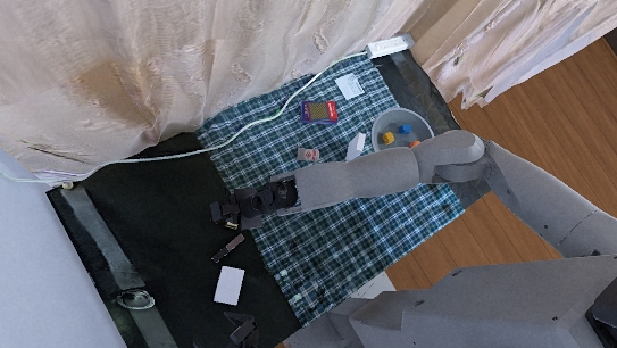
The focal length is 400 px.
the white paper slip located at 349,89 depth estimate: 1.3 m.
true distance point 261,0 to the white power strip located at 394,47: 0.8 m.
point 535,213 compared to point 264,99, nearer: Point 535,213.
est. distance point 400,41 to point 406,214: 0.6 m.
